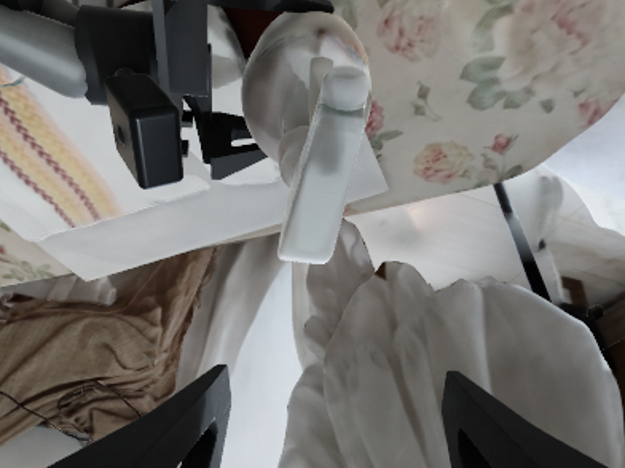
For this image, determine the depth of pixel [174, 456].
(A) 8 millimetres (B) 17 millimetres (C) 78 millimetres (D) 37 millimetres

C

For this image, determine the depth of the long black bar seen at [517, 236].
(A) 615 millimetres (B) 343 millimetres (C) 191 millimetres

A

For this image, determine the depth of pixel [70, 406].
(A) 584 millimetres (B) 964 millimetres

B

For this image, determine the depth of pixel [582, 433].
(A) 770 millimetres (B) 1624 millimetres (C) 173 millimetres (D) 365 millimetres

D

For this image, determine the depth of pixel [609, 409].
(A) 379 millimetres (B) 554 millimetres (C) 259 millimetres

A

